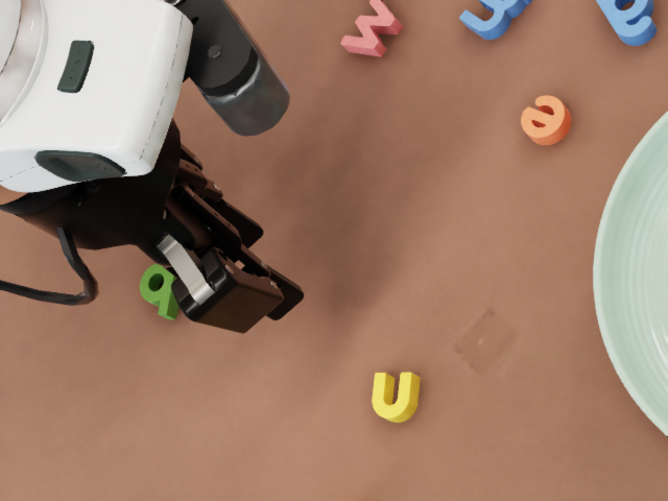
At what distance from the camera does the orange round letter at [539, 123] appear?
0.646 m.

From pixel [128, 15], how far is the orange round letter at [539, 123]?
0.276 m.

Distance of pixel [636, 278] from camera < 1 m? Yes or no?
Yes.

